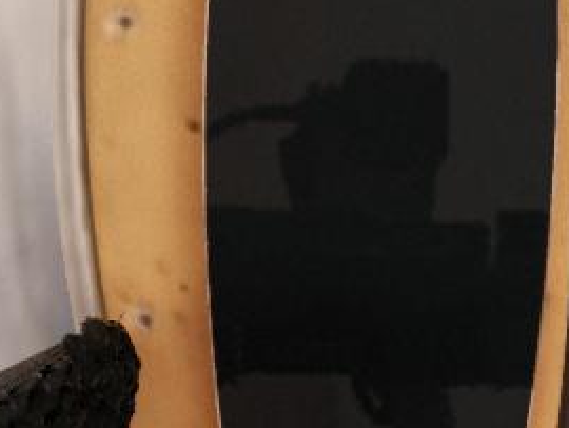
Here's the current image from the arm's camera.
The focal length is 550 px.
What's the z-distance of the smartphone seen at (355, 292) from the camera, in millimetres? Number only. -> 112
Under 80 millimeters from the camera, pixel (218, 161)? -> No
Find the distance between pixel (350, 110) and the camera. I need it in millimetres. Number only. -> 105
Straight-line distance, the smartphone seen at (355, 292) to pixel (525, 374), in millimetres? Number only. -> 43
